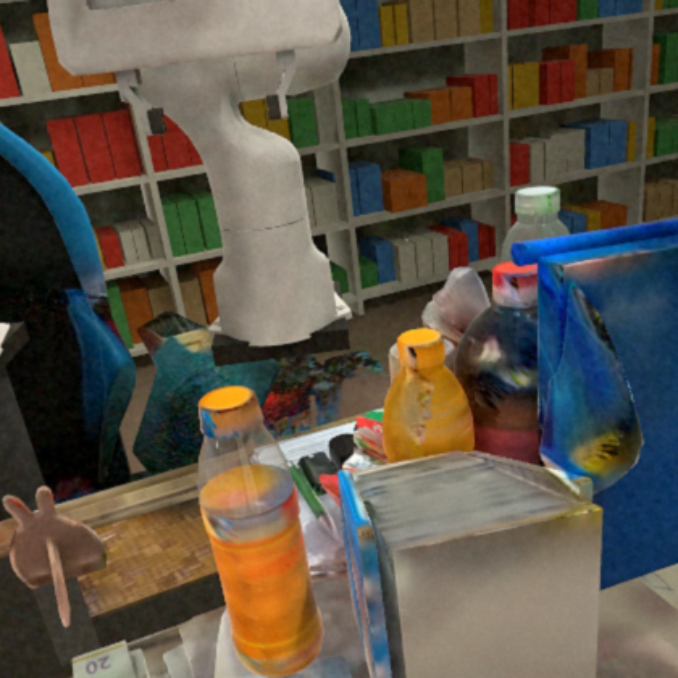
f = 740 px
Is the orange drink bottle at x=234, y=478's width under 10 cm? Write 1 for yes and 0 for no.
1
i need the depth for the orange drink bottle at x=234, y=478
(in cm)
45.0 cm
